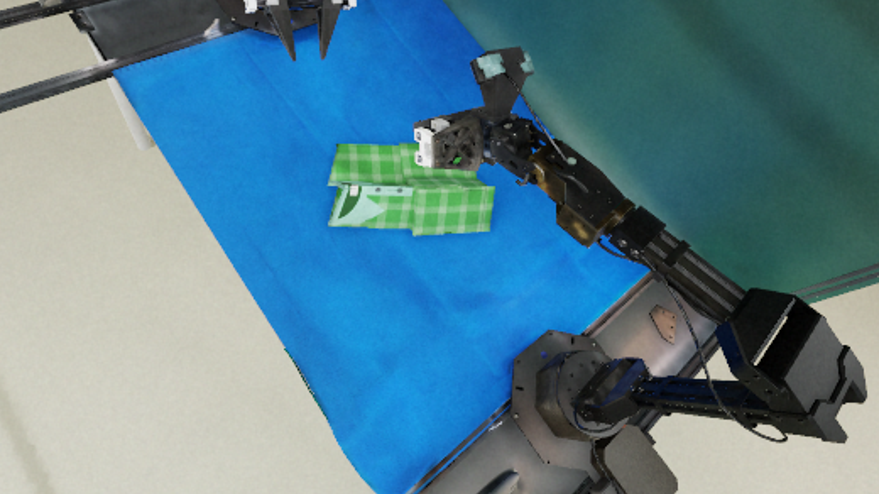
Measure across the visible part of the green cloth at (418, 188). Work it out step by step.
Physical size ≈ 27.6 cm
Edges: (338, 188), (495, 188)
Apparent size = 495 - 338 = 157 px
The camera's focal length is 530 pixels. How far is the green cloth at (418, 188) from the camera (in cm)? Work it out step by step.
Distance from the camera = focal length · physical size / apparent size = 530 · 27.6 / 157 = 93.2 cm
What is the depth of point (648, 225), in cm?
54.1
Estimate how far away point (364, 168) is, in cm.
95.7
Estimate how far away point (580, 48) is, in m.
1.03
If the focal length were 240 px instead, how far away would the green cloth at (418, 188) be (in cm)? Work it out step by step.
Distance from the camera = focal length · physical size / apparent size = 240 · 27.6 / 157 = 42.2 cm
